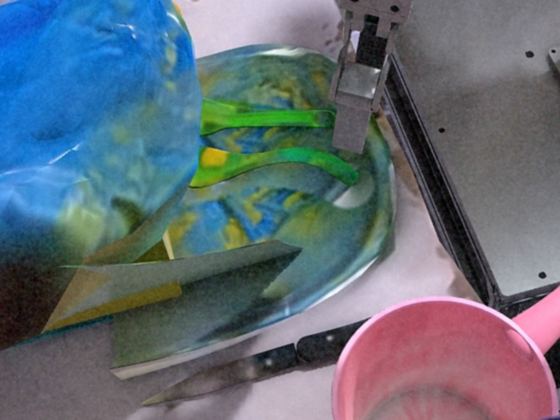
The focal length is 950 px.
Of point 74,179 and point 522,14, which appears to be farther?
point 522,14

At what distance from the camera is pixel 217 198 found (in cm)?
85.4

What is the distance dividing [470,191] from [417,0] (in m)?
0.367

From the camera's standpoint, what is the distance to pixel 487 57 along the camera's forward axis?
4.699ft

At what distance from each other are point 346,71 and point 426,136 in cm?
83.5

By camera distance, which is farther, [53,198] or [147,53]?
[147,53]

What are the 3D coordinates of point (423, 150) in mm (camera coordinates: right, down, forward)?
(230, -95, 1525)

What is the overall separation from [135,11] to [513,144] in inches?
32.26

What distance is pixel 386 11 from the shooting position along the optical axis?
0.530 m

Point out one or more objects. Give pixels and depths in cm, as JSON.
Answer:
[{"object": "olive-yellow strip", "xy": [158, 293], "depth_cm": 78.8}, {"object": "green spatula", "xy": [229, 116], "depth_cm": 88.6}, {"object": "black handled knife", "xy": [205, 379], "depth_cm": 76.9}, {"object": "green spoon", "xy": [210, 172], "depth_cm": 86.2}]

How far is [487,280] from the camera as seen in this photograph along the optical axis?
4.176ft

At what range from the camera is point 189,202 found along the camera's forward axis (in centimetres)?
85.5

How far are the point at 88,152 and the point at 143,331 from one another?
0.210 metres

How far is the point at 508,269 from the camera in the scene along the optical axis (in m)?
1.241

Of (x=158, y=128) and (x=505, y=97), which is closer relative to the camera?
(x=158, y=128)

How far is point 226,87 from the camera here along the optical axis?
925 mm

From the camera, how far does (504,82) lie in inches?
55.30

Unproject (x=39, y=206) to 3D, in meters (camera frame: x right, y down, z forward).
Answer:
(-0.151, -0.002, 0.604)
